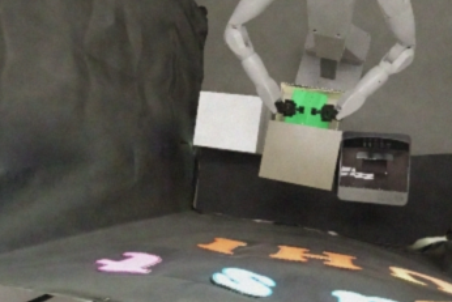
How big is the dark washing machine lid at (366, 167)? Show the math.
True size ≈ 41.1 cm
Edge pixels: (341, 166), (407, 171)
Apparent size = √((407 - 341)² + (171 - 166)²) = 66 px
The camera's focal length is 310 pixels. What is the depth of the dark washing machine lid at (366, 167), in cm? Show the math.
Depth = focal length · true size / apparent size = 310 · 41.1 / 66 = 193.0 cm
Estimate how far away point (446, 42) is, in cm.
257.1
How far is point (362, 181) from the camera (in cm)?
200.6
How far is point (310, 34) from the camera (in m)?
2.430
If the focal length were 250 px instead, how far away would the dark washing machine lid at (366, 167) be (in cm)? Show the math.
Depth = focal length · true size / apparent size = 250 · 41.1 / 66 = 155.7 cm
